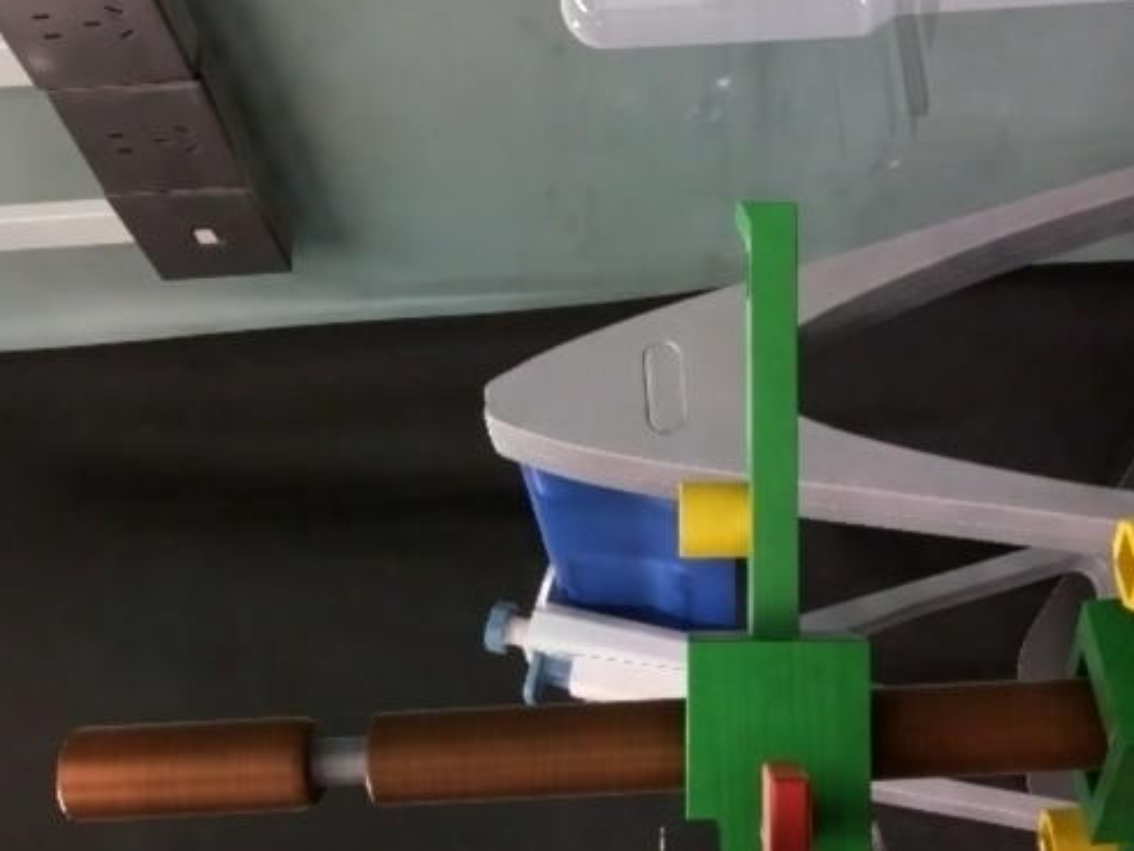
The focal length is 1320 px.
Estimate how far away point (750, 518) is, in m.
0.224
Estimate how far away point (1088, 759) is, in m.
0.223
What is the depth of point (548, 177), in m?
0.862
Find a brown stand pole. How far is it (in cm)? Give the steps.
Pixel: (170, 757)
Endpoints: (370, 723), (374, 802)
Size in pixels = √((374 − 370)² + (802 − 723)²) = 79 px
Physical size ≈ 1.3 cm
Distance = focal length × physical size / size in pixels = 1320 × 1.3 / 79 = 21.7 cm
